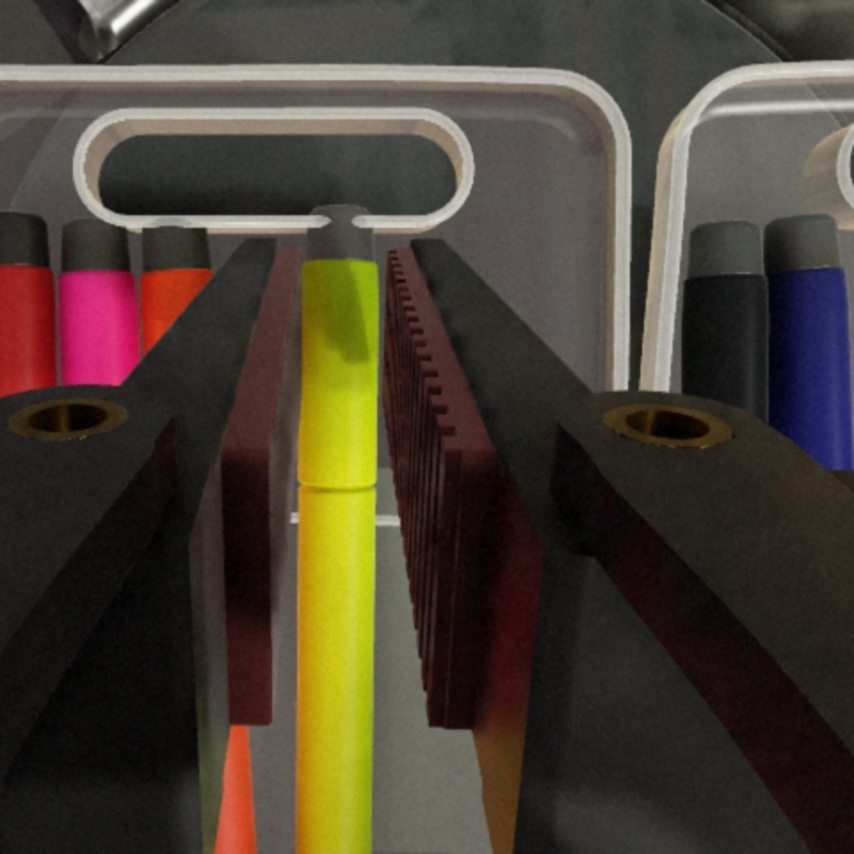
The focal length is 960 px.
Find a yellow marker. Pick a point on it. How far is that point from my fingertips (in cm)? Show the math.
Where the fingertips would meet: pixel (343, 330), depth ≈ 12.5 cm
Yellow marker: pixel (328, 637), depth ≈ 13.9 cm
Forward = object depth − fingertip depth = 13.9 − 12.5 = 1.4 cm
Right of the fingertips ≈ -0.2 cm
Down from the fingertips ≈ 4.3 cm
Distance = √(forward² + right² + down²) = √(1.4² + (-0.2)² + 4.3²) = 4.5 cm
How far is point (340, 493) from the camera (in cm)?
13.8
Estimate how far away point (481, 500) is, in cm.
6.0
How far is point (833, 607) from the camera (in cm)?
3.2
